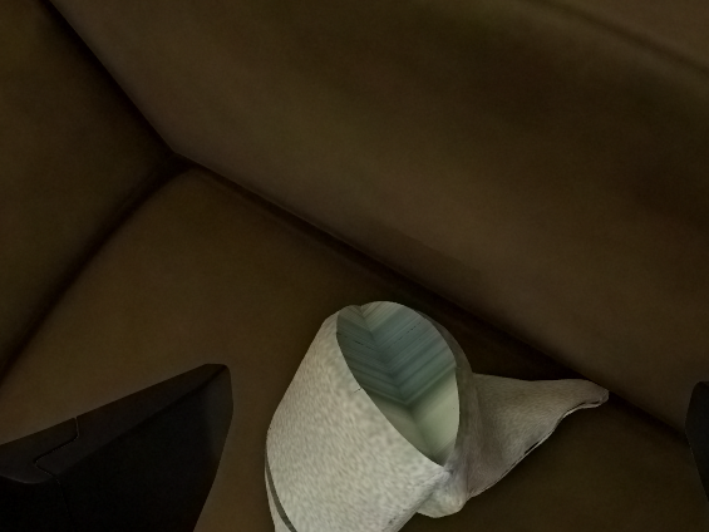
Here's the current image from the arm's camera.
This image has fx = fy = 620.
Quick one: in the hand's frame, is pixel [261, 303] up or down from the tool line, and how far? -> Down 8.3 cm.
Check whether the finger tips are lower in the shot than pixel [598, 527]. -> No.
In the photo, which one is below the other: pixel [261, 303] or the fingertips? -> The fingertips.
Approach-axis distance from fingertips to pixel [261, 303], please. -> 27.7 cm.
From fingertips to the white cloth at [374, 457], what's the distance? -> 12.6 cm.
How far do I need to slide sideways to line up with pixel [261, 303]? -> Left 11.5 cm.
